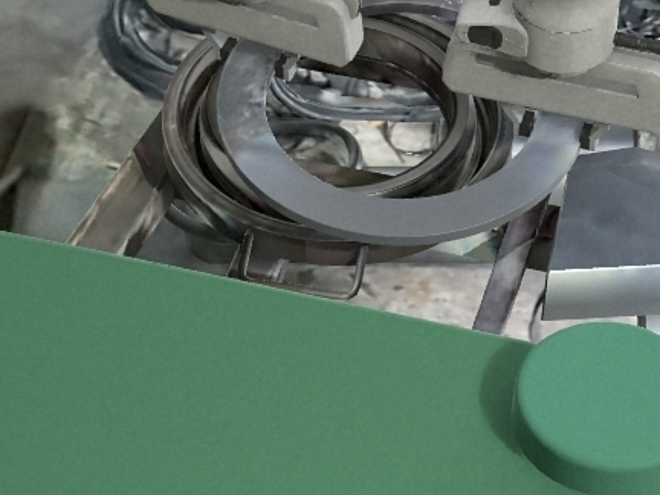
The range from the camera to the spot at pixel (633, 52) is 1.91 meters.
Along the camera's viewing axis, the large flat grey ring at (268, 168) is 1.99 meters out.
Taking depth into account, the spot at pixel (633, 52) and the large flat grey ring at (268, 168) are 0.33 meters apart.
